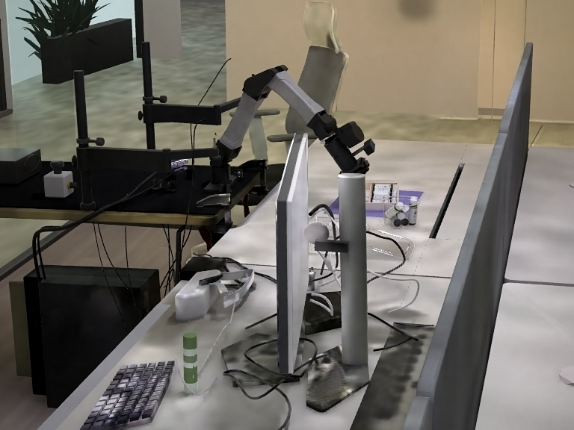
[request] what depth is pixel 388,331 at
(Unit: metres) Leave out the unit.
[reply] 2.82
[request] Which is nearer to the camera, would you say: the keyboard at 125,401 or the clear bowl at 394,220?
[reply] keyboard
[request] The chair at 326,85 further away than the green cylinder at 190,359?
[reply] Yes
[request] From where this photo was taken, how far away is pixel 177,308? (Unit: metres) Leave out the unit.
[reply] 2.88
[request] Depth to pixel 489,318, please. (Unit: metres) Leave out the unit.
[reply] 2.66
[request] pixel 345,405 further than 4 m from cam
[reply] No
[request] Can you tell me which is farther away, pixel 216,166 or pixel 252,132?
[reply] pixel 252,132
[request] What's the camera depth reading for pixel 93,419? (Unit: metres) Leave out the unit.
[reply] 2.34
